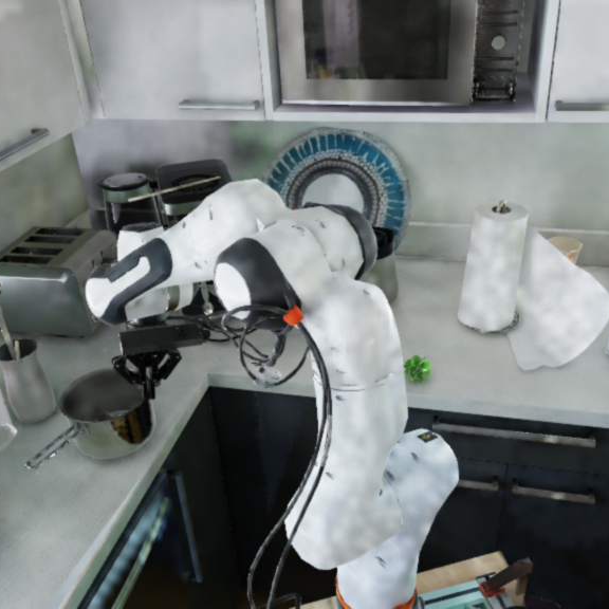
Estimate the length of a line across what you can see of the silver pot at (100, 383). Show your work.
Physical size ≈ 16.5 cm
Edge pixels: (81, 376), (92, 456)
Size in the image = √((92 − 81)² + (456 − 376)²) = 81 px
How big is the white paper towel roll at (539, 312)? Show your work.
Physical size ≈ 34.0 cm
Edge pixels: (469, 242), (580, 352)
Size in the image = √((580 − 469)² + (352 − 242)²) = 156 px
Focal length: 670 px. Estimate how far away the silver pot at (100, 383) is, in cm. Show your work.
Depth = focal length × physical size / size in the image = 670 × 16.5 / 81 = 136.5 cm
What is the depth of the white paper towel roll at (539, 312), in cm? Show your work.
Depth = focal length × physical size / size in the image = 670 × 34.0 / 156 = 146.0 cm
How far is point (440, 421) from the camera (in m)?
1.457
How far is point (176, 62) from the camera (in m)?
1.448
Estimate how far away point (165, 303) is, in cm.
110.0
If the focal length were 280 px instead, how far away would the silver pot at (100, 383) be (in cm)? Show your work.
Depth = focal length × physical size / size in the image = 280 × 16.5 / 81 = 57.0 cm
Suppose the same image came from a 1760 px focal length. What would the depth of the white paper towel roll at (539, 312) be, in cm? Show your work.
Depth = focal length × physical size / size in the image = 1760 × 34.0 / 156 = 383.6 cm
